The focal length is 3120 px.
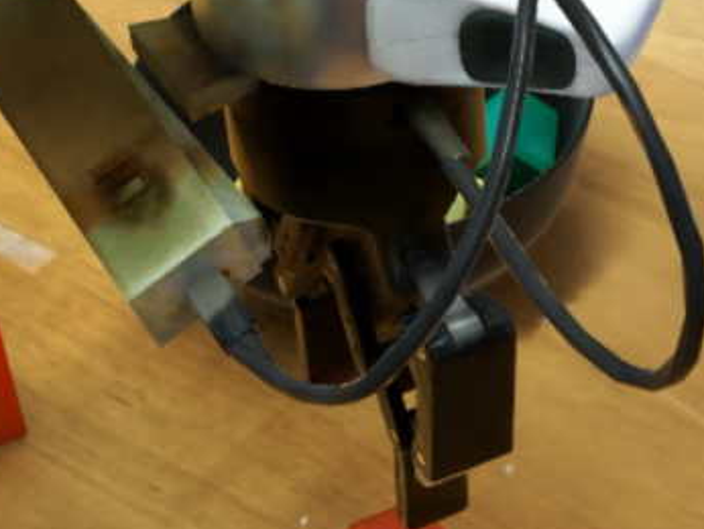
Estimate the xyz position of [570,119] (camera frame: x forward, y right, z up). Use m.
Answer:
(1.156, 0.081, 0.054)

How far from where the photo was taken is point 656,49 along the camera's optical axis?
4.085ft

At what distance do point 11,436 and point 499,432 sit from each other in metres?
0.259

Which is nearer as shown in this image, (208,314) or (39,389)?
(208,314)

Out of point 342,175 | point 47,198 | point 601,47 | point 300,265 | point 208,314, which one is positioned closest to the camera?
point 601,47

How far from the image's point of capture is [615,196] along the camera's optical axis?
3.875 feet

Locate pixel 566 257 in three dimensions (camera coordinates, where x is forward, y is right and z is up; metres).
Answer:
(1.157, 0.080, 0.003)

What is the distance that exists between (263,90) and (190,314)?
78 millimetres

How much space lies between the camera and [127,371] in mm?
1127

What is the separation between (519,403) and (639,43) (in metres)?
0.299

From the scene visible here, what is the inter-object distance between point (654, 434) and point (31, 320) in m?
0.235

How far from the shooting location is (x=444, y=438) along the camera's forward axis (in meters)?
0.890

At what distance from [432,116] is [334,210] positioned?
0.151ft

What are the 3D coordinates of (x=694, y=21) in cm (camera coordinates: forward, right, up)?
(125.7, 13.8, 9.8)

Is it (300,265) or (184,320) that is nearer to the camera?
(184,320)

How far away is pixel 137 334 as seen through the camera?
1.141 m

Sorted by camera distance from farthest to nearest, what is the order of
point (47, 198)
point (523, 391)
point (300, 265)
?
1. point (47, 198)
2. point (523, 391)
3. point (300, 265)

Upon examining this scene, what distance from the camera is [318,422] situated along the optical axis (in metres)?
1.101

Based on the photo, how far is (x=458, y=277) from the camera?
70.0 centimetres

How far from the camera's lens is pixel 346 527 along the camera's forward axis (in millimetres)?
1063

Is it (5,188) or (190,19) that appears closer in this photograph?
(190,19)

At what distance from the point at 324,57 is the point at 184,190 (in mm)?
54

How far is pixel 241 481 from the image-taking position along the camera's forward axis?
1.082m
